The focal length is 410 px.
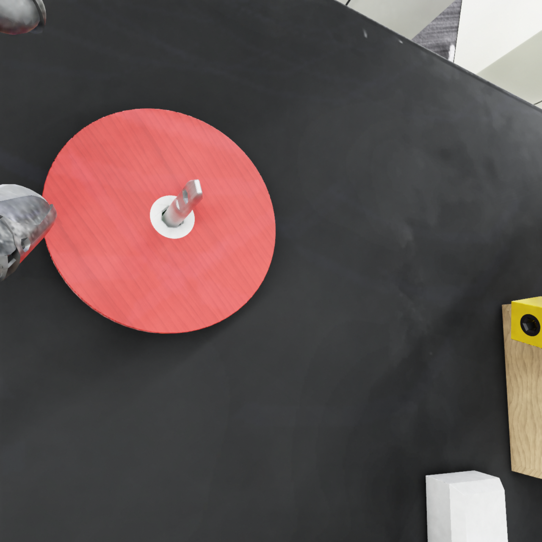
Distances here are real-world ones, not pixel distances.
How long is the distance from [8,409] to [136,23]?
25.7 centimetres

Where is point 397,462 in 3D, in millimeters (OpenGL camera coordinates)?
(98, -148, -318)

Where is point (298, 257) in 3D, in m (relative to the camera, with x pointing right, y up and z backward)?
(0.021, 0.010, -0.310)

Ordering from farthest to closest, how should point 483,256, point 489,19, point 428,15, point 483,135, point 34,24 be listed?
point 489,19 → point 428,15 → point 483,135 → point 483,256 → point 34,24

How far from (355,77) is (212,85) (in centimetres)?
14.0

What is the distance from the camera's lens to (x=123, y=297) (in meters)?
0.204

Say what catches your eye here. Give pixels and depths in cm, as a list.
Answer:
- red disc (226,255): 23.2 cm
- stem (193,189): 18.1 cm

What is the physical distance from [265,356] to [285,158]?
0.497 ft

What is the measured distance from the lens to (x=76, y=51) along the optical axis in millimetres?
263

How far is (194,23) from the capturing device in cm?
30.4

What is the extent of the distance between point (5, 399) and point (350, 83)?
0.346 m

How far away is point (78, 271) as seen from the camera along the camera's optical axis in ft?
0.646

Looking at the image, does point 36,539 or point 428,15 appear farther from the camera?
point 428,15

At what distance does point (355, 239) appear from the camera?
1.105ft

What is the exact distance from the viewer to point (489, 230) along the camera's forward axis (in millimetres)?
415

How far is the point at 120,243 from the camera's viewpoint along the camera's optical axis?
0.681ft

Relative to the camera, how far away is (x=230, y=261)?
23.2cm

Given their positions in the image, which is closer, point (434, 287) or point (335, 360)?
point (335, 360)
